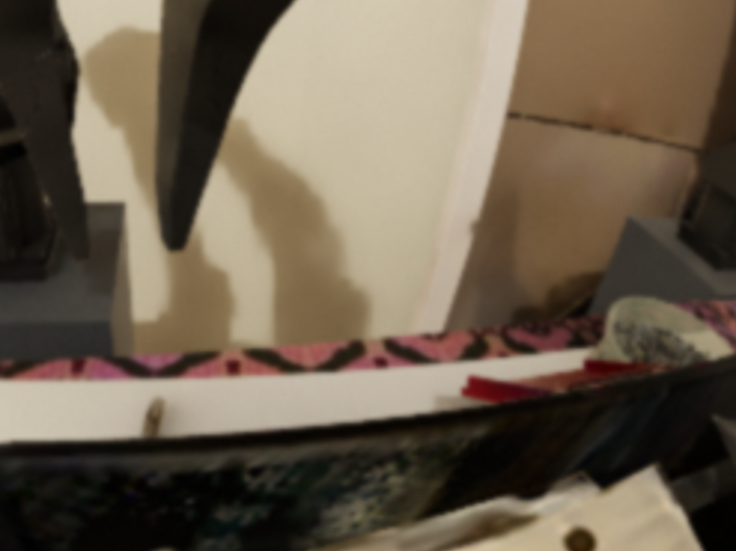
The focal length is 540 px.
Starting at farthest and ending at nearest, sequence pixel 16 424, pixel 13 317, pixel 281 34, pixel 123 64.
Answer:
pixel 281 34
pixel 123 64
pixel 13 317
pixel 16 424

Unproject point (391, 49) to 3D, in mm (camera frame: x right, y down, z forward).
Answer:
(47, -329, 758)

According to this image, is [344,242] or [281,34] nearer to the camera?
[281,34]

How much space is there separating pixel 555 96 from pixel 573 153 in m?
0.122

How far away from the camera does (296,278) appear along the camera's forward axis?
3.048 feet

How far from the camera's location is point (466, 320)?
42.69 inches

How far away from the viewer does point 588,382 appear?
13.7 cm

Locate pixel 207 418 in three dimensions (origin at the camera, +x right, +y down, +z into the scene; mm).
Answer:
(-58, 53, 189)

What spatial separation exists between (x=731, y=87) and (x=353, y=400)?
1.226 m

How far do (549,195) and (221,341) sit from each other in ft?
2.169

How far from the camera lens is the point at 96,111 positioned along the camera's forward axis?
0.662 metres

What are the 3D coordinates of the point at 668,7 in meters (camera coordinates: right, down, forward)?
(0.589, -0.478, 0.835)

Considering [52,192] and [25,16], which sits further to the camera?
[52,192]

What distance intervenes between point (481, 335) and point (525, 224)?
29.91 inches

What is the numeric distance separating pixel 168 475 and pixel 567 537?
0.261 feet

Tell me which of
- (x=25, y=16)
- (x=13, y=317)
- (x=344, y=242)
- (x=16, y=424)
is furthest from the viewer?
(x=344, y=242)

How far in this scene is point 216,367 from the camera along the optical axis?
22.4 cm

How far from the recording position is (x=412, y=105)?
819 millimetres

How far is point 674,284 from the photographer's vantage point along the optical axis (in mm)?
474

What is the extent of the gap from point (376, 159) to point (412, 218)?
0.136 meters

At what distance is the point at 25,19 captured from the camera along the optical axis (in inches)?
3.13

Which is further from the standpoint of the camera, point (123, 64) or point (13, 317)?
point (123, 64)

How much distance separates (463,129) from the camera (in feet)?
2.824
